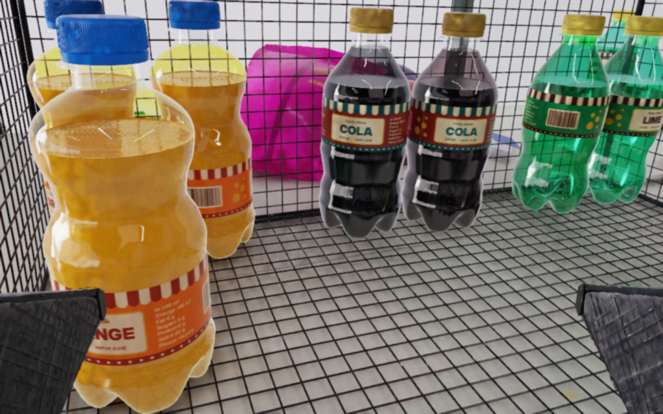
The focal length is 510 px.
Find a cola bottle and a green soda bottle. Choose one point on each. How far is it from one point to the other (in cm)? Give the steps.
Cola bottle: pixel (450, 149), depth ≈ 35.7 cm
Green soda bottle: pixel (575, 110), depth ≈ 38.7 cm
Difference across the image ≈ 10.6 cm
Depth difference = 38.7 - 35.7 = 3.0 cm
Distance = sqrt(difference across the image^2 + depth difference^2) = sqrt(10.6^2 + 3.0^2) = 11.0 cm
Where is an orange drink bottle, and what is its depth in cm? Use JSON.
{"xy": [134, 154], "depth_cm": 17.1}
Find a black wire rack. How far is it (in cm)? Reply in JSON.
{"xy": [646, 198], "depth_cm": 46.2}
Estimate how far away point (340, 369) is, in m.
0.253
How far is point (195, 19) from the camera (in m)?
0.288
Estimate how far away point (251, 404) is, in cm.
22.6
